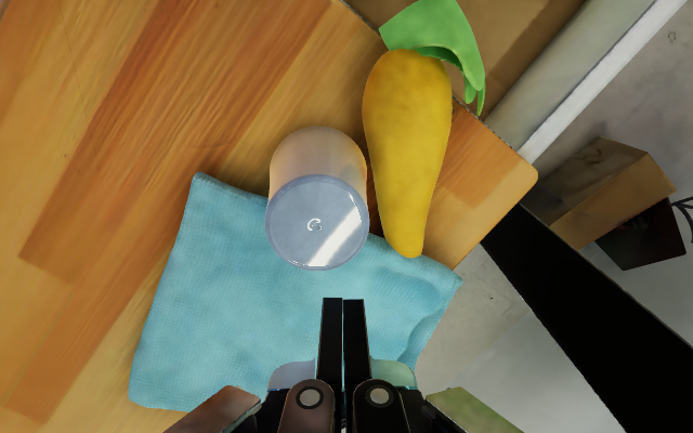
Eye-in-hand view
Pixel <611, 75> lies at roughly 0.218 metres from the camera.
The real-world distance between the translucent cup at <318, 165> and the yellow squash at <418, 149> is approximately 0.044 metres.
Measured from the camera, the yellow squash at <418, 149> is 0.176 metres away.
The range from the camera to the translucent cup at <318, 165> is 0.160 metres.
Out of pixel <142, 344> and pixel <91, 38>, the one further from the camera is pixel <142, 344>.
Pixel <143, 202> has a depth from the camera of 0.217 metres.
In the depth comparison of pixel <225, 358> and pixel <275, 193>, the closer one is pixel <275, 193>.
